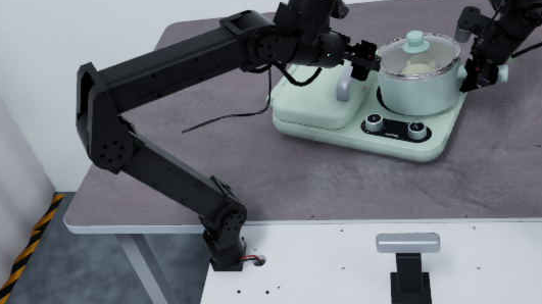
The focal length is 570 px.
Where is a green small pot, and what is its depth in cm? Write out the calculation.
Location: (397, 95)
Edges: (381, 96), (461, 82)
Apparent span = √((461 − 381)² + (96 − 82)²) = 81 px
Physical span ≈ 14.9 cm
Distance from the camera = focal length × physical span ÷ apparent span = 570 × 14.9 ÷ 81 = 104.9 cm
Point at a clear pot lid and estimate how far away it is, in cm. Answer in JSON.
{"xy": [411, 60], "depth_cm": 106.1}
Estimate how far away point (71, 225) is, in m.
1.168
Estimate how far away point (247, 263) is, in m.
0.999
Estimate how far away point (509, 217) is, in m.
0.953
